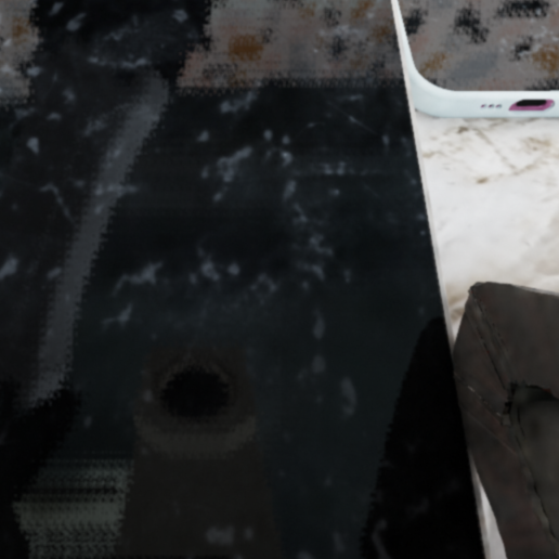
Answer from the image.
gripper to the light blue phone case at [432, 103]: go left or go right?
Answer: right
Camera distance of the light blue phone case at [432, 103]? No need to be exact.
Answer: 7 inches
